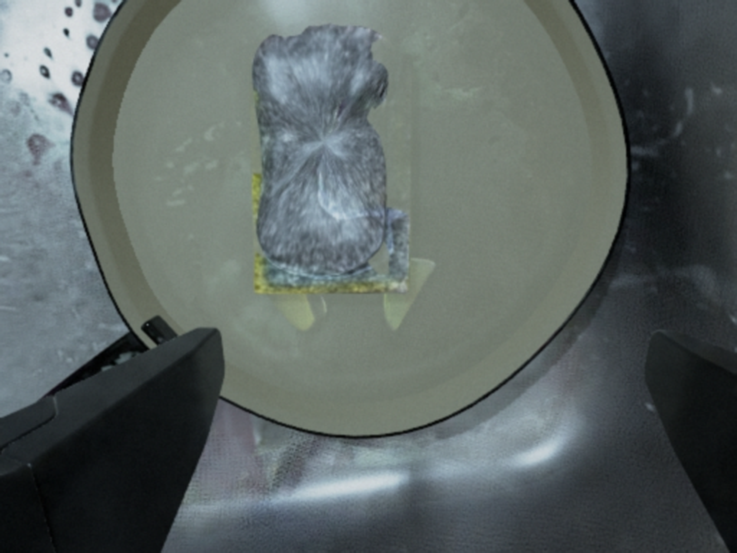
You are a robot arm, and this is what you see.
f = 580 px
### From the camera, how far is the spot at (x=259, y=110)? Use mm.
249 millimeters

### Camera distance of the spot at (x=323, y=182)? Use mm.
254 millimeters

### What's the camera depth reading for the spot at (x=115, y=507)? Use mm.
75 millimeters

### What's the distance from my viewpoint to the spot at (x=710, y=533)? Use mm.
209 millimeters

### Give me the range from the camera to the spot at (x=423, y=514). Use mm.
288 millimeters

